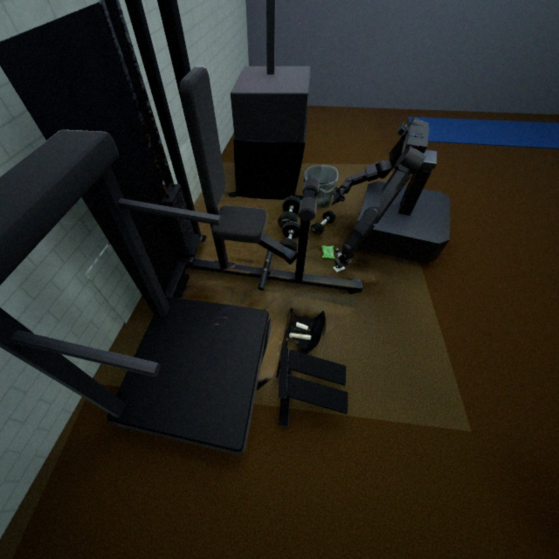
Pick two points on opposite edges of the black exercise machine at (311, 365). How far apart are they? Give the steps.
Actual span ≈ 36.0 cm
Edge pixels: (277, 368), (342, 364)
Span in pixels = √((342 - 277)² + (368 - 364)²) = 65 px
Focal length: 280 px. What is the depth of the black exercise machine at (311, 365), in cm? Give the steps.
Depth = focal length · actual span / span in pixels = 280 · 36.0 / 65 = 155.1 cm
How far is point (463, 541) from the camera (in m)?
1.205
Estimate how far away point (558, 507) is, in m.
1.255
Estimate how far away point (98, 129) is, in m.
1.250
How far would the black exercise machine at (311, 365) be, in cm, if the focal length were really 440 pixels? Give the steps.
Depth = focal length · actual span / span in pixels = 440 · 36.0 / 65 = 243.7 cm
